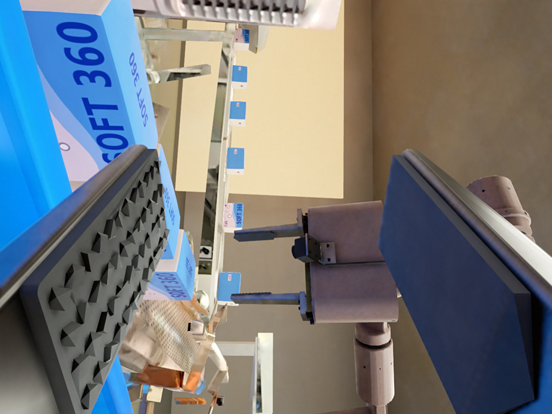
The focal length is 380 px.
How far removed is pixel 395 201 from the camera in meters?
0.084

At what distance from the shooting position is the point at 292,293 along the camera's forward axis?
453 millimetres

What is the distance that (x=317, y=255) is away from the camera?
44.0 cm

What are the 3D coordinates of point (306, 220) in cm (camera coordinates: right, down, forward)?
(4.1, 1.8, 50.6)

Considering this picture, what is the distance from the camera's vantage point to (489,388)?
4.8cm

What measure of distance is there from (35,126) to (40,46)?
0.082 meters

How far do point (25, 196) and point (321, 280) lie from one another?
336 millimetres

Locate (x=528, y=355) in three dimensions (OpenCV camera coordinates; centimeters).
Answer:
(2.8, 1.7, 4.3)

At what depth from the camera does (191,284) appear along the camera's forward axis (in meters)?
0.527

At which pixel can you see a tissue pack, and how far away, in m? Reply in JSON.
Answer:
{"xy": [237, 167], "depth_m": 1.905}

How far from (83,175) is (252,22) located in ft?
4.833

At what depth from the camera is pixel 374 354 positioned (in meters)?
0.700

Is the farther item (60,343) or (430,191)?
(430,191)

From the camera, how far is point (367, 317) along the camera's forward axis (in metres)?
0.429

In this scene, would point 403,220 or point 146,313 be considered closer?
point 403,220

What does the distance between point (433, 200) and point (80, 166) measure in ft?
0.898

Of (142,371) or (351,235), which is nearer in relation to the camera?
(351,235)

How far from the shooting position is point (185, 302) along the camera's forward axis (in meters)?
0.918
